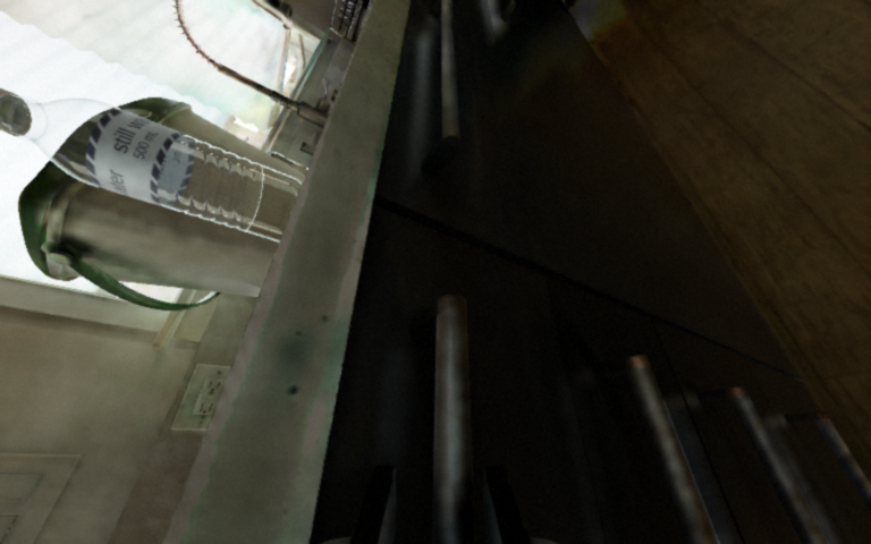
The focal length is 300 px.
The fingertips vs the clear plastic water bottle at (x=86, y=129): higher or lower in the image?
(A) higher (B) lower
B
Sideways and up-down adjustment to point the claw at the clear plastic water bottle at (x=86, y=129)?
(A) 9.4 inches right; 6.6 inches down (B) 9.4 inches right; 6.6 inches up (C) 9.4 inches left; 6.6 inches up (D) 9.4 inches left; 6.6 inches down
C
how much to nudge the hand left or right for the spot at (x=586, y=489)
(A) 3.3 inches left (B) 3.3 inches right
B
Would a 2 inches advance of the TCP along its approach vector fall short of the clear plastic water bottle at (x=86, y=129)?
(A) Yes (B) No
A
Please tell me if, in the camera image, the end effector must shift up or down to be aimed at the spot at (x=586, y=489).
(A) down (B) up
A
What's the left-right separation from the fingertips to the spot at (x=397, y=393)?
0.7 inches left
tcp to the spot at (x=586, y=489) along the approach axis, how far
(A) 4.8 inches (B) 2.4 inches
B
